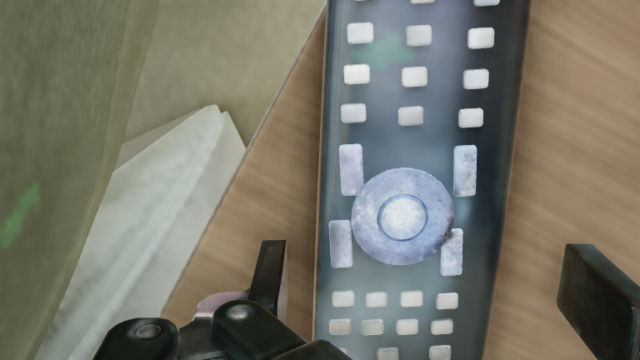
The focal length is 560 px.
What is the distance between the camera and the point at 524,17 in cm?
13.7

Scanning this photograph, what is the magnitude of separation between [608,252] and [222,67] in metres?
0.621

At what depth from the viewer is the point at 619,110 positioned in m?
0.170

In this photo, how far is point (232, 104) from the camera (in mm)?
754

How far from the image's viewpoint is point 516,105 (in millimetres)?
145

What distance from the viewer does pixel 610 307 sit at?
13.4 cm

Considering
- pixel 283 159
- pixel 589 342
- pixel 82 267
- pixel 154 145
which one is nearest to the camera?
pixel 589 342

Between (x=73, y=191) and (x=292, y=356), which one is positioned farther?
(x=73, y=191)

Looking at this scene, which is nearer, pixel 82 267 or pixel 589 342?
pixel 589 342

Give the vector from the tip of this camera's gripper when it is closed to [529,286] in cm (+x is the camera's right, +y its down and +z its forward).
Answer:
(4.0, 1.3, 1.5)

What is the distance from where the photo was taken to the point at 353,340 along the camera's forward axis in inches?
6.47

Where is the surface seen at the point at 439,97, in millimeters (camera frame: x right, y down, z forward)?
(31, -21, 142)

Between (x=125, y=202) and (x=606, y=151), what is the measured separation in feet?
1.017

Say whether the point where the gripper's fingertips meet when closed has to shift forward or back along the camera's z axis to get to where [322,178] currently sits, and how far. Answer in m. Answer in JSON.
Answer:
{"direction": "back", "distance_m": 0.022}

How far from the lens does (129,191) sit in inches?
16.13

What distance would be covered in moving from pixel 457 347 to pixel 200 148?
0.398 m

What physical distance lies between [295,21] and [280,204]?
0.586 m

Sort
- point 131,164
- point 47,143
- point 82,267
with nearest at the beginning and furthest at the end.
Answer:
1. point 47,143
2. point 82,267
3. point 131,164

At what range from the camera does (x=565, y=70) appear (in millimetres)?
165

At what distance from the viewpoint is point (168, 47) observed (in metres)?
0.727

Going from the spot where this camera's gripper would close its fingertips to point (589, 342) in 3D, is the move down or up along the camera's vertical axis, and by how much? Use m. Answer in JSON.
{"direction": "down", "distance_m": 0.019}

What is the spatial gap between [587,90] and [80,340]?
23.2 centimetres

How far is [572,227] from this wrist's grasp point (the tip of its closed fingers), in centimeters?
5.3

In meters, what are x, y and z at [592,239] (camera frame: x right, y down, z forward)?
(0.090, 0.020, 0.184)

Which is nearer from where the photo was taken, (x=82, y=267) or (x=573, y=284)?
(x=573, y=284)

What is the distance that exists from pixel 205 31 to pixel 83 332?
0.535 m

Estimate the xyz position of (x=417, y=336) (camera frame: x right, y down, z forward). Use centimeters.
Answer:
(2.9, 4.6, 16.5)
